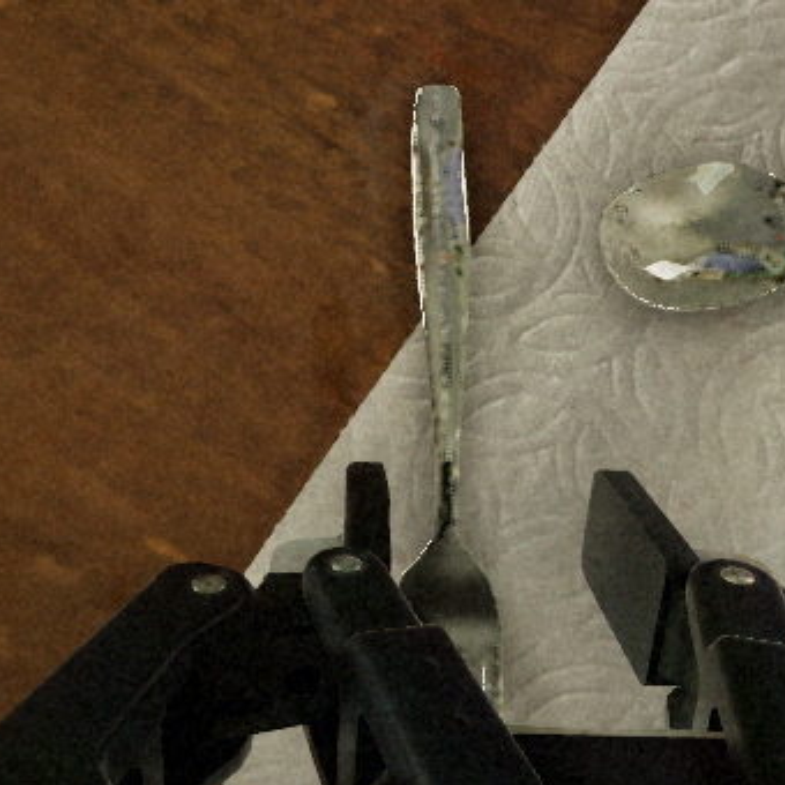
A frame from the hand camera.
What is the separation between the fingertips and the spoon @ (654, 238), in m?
0.101 meters

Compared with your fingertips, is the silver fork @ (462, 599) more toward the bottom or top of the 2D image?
Bottom

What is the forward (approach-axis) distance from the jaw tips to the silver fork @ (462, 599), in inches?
1.3 inches

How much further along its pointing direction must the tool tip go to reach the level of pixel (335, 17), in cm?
12.0 centimeters

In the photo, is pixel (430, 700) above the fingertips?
No

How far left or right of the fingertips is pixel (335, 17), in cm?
Left: 2.8 centimeters

